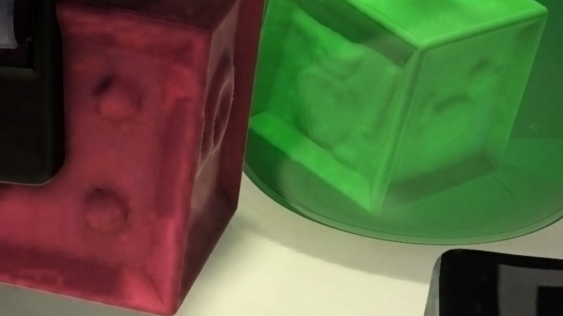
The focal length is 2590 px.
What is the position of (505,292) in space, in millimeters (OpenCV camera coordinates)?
(39, 23, 449)

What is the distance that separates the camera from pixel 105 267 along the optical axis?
17.57 inches

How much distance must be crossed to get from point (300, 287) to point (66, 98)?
0.224 m

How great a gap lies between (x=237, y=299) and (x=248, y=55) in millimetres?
173

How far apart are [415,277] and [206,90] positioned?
0.731ft

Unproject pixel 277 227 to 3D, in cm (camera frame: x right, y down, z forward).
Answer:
(-0.1, 1.9, 69.0)

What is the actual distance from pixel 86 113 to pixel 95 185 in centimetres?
1.3

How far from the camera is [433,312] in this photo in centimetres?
44.7

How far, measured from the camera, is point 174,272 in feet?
1.447

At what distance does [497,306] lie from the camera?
1.453 ft

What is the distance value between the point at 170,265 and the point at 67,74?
0.121ft

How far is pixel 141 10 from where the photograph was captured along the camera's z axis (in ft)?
1.433

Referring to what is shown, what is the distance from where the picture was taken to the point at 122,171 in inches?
17.32

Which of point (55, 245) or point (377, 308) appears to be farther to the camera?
point (377, 308)

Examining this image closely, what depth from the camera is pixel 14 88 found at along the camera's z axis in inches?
17.01

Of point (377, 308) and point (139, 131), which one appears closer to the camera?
point (139, 131)

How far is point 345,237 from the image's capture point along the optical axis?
2.256ft

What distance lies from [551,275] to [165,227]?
7.1 cm

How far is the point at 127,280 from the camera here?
0.445m

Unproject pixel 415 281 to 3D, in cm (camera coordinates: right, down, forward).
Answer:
(3.4, 3.2, 66.3)
